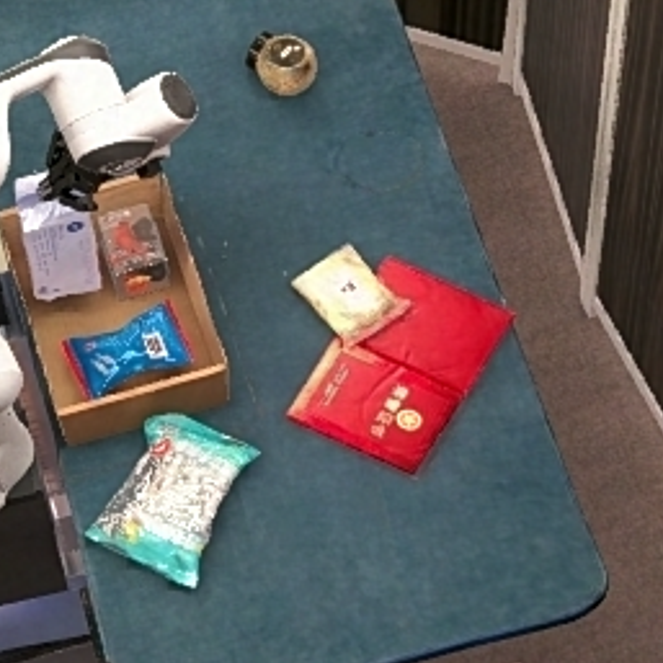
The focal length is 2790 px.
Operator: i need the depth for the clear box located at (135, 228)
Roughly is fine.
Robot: It's roughly 422cm from the lens.
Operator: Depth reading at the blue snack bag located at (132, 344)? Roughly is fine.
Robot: 413cm, roughly.
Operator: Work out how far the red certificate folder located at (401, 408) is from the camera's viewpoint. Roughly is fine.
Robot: Approximately 413cm.
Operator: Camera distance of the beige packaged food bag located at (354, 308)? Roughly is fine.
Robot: Its depth is about 419cm.
